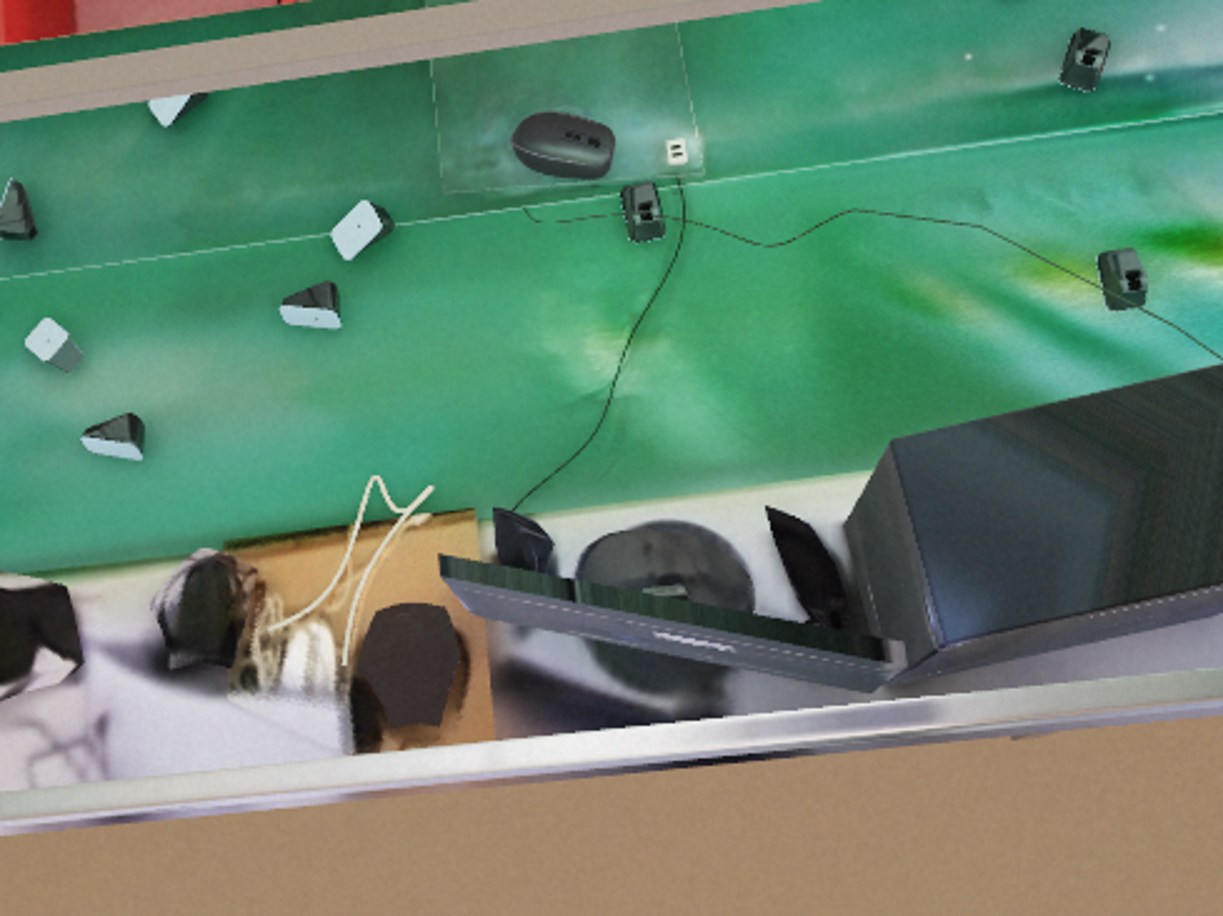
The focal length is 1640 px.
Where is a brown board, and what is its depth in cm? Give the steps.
Pixel: (288, 569)
Edges: (240, 646), (484, 626)
Size in pixels = √((484 − 240)² + (646 − 626)²) = 245 px
Physical size ≈ 28.1 cm
Depth = focal length × physical size ÷ size in pixels = 1640 × 28.1 ÷ 245 = 188.1 cm
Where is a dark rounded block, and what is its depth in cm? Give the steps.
Pixel: (393, 664)
Edges: (408, 603), (408, 725)
Size in pixels = 725 − 603 = 122 px
Physical size ≈ 13.6 cm
Depth = focal length × physical size ÷ size in pixels = 1640 × 13.6 ÷ 122 = 182.8 cm
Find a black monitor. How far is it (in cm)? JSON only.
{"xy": [706, 611], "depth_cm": 150.0}
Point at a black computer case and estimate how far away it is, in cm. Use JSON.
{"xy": [946, 539], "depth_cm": 141.6}
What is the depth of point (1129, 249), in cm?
183.9
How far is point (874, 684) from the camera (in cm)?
164.2
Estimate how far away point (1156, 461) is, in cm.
140.6
